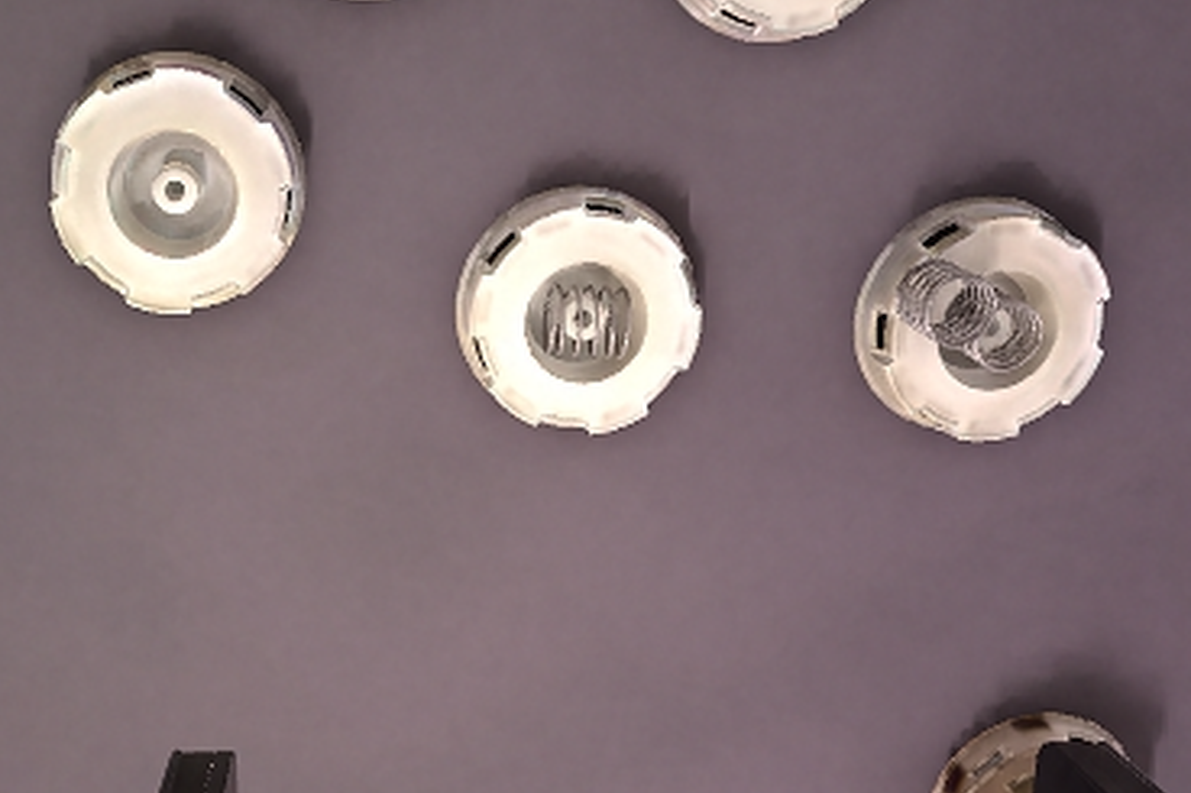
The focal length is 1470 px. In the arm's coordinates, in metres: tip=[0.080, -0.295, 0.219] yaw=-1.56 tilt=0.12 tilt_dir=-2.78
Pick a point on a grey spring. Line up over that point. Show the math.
Grey spring: pixel (907, 312)
Going straight down, the gripper lands at: (450, 310)
Offset right in the image ≈ 0.116 m
Offset up in the image ≈ 0.004 m
Image right, in the arm's axes = (cos(yaw), sin(yaw)) = (cos(-1.56), sin(-1.56)) = (0.011, -1.000)
Image up, in the arm's axes = (-sin(yaw), cos(yaw)) = (1.000, 0.011)
Move = offset right × image right + offset up × image up = 0.116 × (0.011, -1.000) + 0.004 × (1.000, 0.011) = (0.005, -0.116) m
Goal = tip + move = (0.080, -0.295) + (0.005, -0.116) = (0.085, -0.411) m
Distance to move = √(0.005² + (-0.116)²) = 0.116 m
Lined up before moving (within 0.02 m)? 0.116 ≥ 0.02, so no
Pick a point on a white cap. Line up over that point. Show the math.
White cap: pixel (134, 195)
Going straight down, the gripper lands at: (450, 310)
Offset right in the image ≈ -0.084 m
Offset up in the image ≈ 0.032 m
Image right, in the arm's axes = (cos(yaw), sin(yaw)) = (cos(-1.56), sin(-1.56)) = (0.011, -1.000)
Image up, in the arm's axes = (-sin(yaw), cos(yaw)) = (1.000, 0.011)
Move = offset right × image right + offset up × image up = -0.084 × (0.011, -1.000) + 0.032 × (1.000, 0.011) = (0.031, 0.084) m
Goal = tip + move = (0.080, -0.295) + (0.031, 0.084) = (0.111, -0.211) m
Distance to move = √(0.031² + 0.084²) = 0.090 m
Lined up before moving (within 0.02 m)? 0.090 ≥ 0.02, so no
